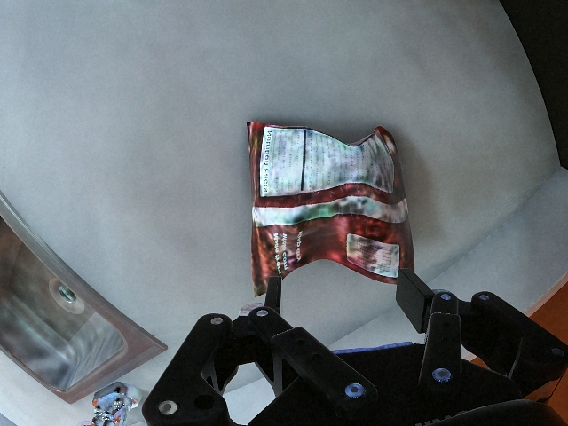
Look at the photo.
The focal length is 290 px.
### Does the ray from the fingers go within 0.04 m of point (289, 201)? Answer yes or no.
No

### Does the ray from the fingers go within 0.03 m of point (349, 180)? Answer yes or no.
No

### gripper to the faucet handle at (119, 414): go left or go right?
left

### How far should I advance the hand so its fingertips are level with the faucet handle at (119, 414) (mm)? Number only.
88

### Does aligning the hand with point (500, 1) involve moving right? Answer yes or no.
Yes

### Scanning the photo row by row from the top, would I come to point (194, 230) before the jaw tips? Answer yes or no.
Yes

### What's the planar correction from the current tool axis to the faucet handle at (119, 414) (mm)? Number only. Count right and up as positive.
(-282, -287)

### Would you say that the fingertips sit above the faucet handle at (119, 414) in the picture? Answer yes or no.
Yes

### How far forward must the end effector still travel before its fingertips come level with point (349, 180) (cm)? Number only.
1.5

